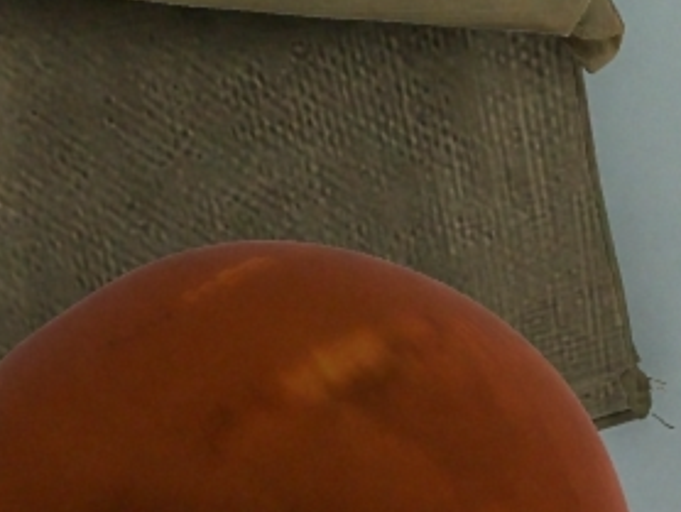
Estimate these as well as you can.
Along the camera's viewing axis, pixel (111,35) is 211 mm out.
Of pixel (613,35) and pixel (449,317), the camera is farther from pixel (613,35).
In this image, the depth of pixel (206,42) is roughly 212 mm.
